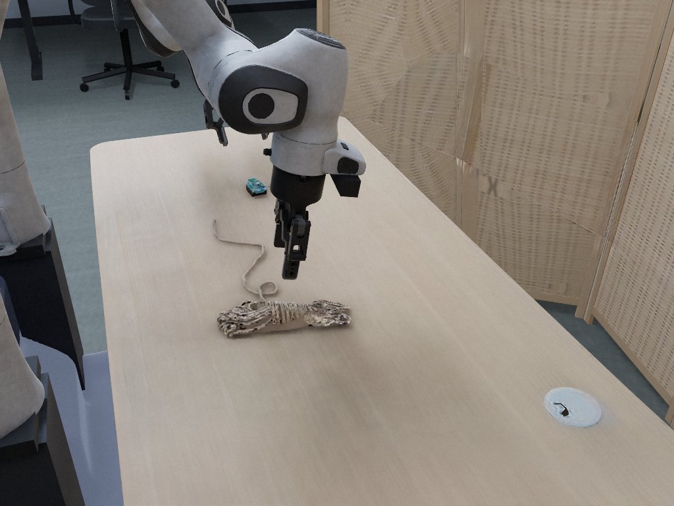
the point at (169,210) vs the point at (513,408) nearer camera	The point at (513,408)
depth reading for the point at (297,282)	1.167 meters
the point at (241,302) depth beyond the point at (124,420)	0.233 meters
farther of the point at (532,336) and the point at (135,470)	The point at (532,336)
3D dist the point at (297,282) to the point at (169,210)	0.388 meters
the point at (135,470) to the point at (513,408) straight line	0.501 meters
